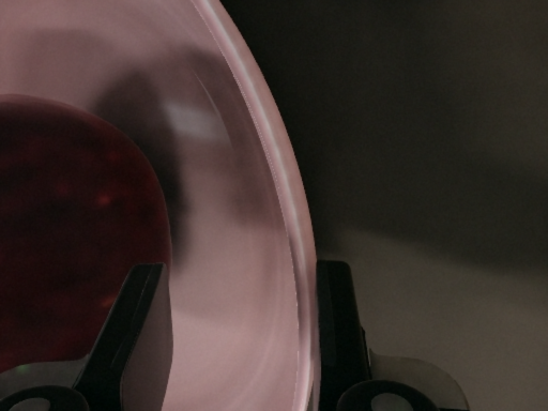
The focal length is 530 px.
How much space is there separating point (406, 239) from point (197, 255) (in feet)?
0.200

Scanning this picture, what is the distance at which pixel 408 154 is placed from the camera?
0.113m

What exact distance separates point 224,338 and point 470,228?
7.9 centimetres

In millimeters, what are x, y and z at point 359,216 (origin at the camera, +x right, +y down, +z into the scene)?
(20, 3, 124)

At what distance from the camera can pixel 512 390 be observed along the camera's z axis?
11.4cm

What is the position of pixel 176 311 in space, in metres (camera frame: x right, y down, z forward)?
(-0.030, 0.033, 0.164)

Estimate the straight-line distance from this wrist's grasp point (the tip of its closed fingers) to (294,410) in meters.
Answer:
0.025

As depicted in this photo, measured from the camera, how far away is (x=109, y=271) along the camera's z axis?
119mm

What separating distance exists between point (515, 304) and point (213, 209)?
0.076m

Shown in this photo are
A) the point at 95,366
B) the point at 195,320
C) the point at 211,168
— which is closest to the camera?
the point at 95,366

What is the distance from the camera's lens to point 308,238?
0.330 ft

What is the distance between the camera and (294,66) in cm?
12.3

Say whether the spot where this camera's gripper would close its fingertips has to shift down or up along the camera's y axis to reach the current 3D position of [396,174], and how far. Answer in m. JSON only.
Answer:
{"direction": "up", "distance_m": 0.026}

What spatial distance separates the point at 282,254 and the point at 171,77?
5.4 centimetres

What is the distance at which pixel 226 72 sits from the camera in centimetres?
12.1

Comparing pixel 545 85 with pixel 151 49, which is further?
pixel 151 49

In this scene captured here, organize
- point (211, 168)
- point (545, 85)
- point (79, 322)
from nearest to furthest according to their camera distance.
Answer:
point (545, 85)
point (79, 322)
point (211, 168)

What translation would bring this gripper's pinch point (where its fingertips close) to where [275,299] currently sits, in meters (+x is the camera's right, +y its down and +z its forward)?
(0.007, 0.005, 0.031)

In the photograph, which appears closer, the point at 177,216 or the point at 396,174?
the point at 396,174

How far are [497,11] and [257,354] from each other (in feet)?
0.333

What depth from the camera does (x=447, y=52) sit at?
102 mm

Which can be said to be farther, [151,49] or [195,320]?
[195,320]

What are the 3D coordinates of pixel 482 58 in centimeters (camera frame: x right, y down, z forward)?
(3.9, -2.8, 9.9)

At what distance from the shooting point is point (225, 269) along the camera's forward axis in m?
0.146

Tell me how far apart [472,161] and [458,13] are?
0.028m

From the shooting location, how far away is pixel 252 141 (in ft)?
0.409

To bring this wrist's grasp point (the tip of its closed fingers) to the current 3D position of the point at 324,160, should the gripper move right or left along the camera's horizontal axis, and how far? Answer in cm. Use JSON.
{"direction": "right", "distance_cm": 1.8}
